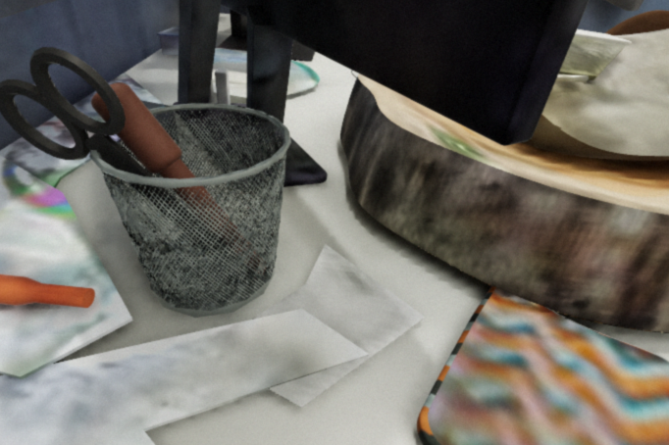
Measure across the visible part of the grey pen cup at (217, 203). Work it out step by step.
Actual size: about 11.1 cm
Opposite edges: (171, 104), (259, 295)
Size in the image = sqrt((259 - 171)^2 + (295 - 104)^2) = 210 px
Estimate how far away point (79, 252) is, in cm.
19.9
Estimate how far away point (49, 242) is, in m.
0.20
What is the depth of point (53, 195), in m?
0.24
